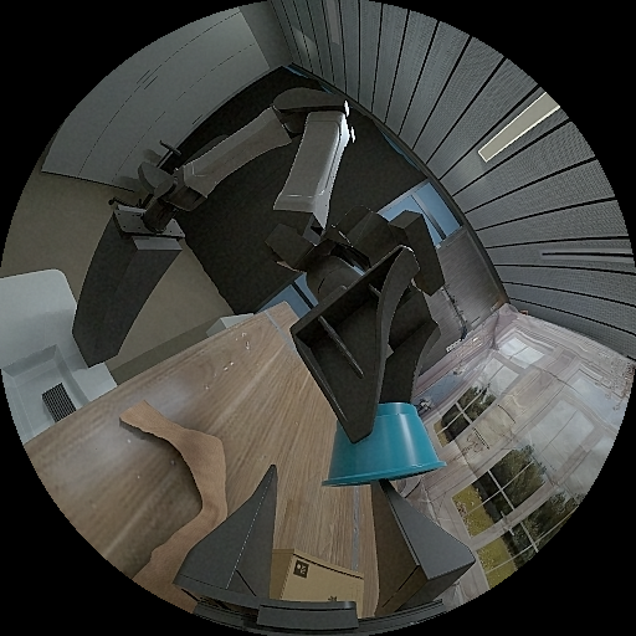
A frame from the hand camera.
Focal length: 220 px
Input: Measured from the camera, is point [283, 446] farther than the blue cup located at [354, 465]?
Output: yep
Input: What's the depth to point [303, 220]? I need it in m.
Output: 0.235 m
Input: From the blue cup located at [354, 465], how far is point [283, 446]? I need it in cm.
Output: 29.8 cm
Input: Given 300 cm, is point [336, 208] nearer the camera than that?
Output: yep
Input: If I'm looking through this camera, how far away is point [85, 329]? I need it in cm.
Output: 37.5 cm
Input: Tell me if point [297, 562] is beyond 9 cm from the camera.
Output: yep
